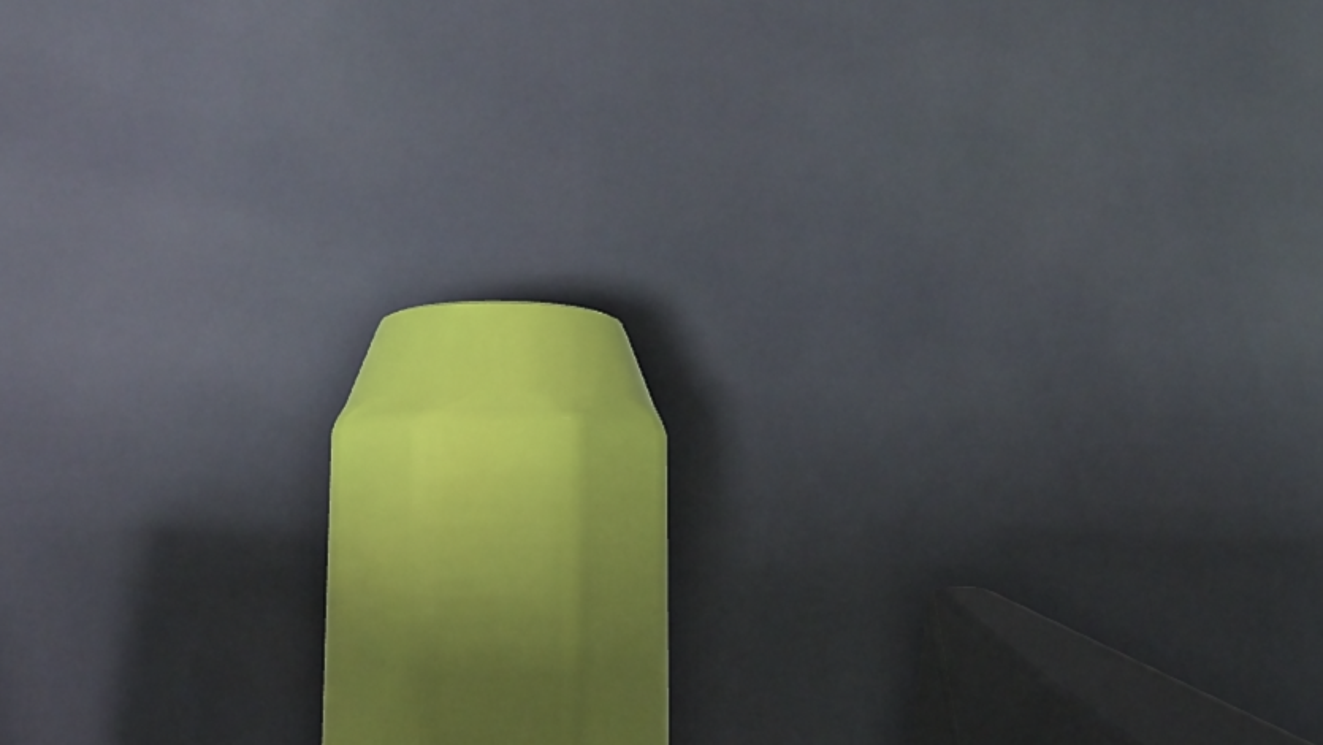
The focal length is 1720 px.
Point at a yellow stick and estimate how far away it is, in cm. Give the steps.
Location: (471, 587)
Edges: (328, 547), (667, 547)
Size in pixels = 667 - 328 = 339 px
Actual size ≈ 1.8 cm
Depth = focal length · actual size / size in pixels = 1720 · 1.8 / 339 = 9.1 cm
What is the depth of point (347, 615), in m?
0.090
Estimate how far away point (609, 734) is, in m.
0.087
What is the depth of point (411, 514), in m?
0.087
